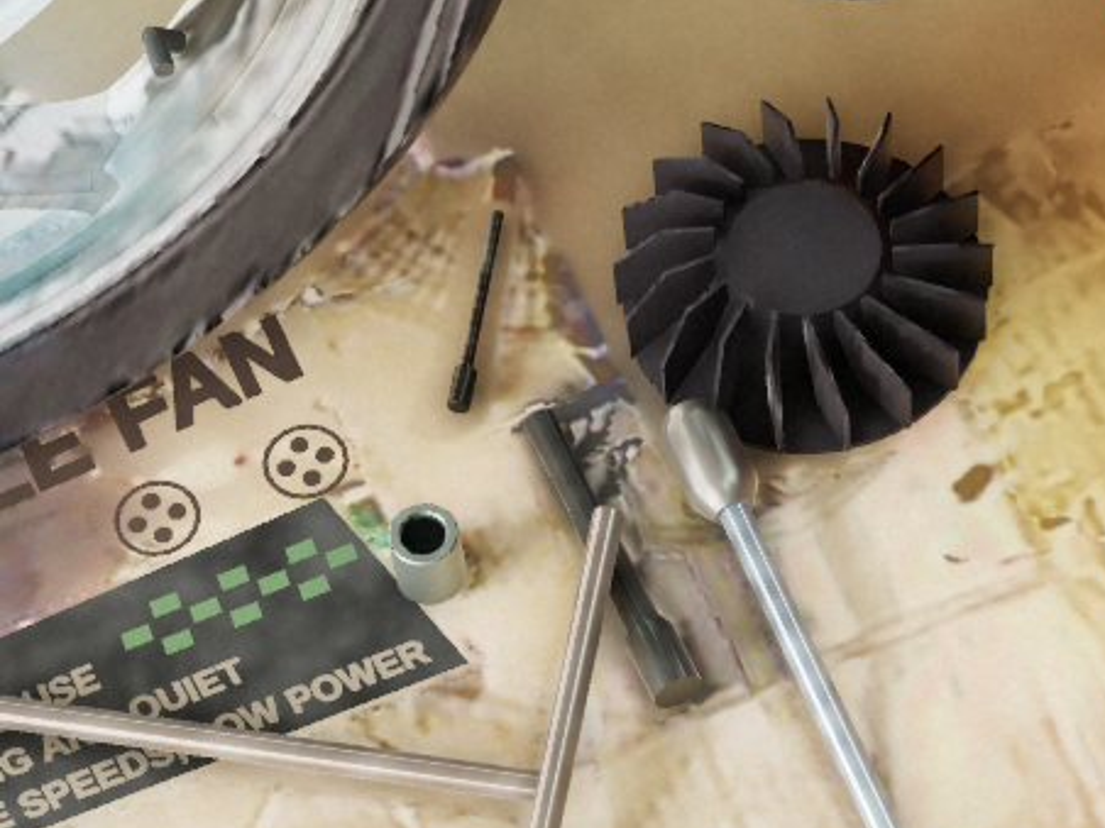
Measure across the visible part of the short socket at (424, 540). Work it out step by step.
Real size ≈ 3.6 cm
Edges: (417, 503), (437, 605)
Apparent size = sqrt((437 - 417)^2 + (605 - 503)^2) = 104 px
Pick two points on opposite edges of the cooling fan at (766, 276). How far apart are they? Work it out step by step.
Real size ≈ 12.8 cm
Edges: (614, 276), (994, 276)
Apparent size = 994 - 614 = 380 px
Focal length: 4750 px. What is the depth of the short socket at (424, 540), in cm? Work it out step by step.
Distance = focal length * real size / apparent size = 4750 * 3.6 / 104 = 164.4 cm
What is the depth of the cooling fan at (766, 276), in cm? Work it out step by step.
Distance = focal length * real size / apparent size = 4750 * 12.8 / 380 = 160.0 cm
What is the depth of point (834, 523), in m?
1.568
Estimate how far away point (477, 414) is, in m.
1.587
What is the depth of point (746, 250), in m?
1.580
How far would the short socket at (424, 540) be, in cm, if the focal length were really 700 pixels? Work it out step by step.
Distance = focal length * real size / apparent size = 700 * 3.6 / 104 = 24.2 cm
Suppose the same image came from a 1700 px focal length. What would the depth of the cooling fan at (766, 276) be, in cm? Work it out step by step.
Distance = focal length * real size / apparent size = 1700 * 12.8 / 380 = 57.3 cm
